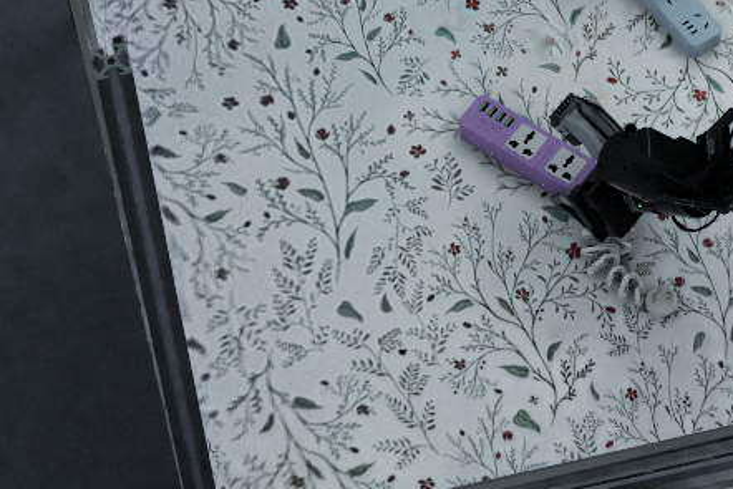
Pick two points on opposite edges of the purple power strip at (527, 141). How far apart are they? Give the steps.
Physical size: about 5.5 cm
Edge pixels: (510, 170), (537, 126)
Size in the image = sqrt((537 - 510)^2 + (170 - 126)^2) = 52 px
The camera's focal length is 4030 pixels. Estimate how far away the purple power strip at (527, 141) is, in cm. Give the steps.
Distance = focal length * physical size / size in the image = 4030 * 5.5 / 52 = 426.2 cm
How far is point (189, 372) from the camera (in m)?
3.639
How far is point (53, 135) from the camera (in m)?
5.205
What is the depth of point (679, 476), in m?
4.949
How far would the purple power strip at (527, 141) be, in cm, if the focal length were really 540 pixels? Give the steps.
Distance = focal length * physical size / size in the image = 540 * 5.5 / 52 = 57.1 cm
